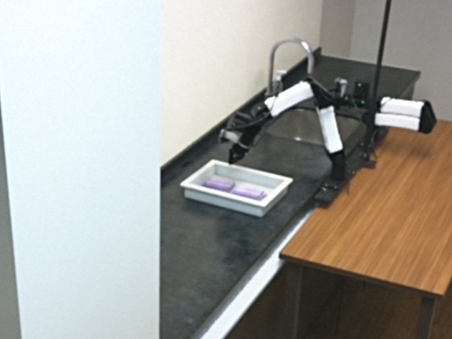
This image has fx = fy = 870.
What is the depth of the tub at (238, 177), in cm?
354.6
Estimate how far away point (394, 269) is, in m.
3.10
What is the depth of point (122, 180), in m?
2.05
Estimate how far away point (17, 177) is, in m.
1.66
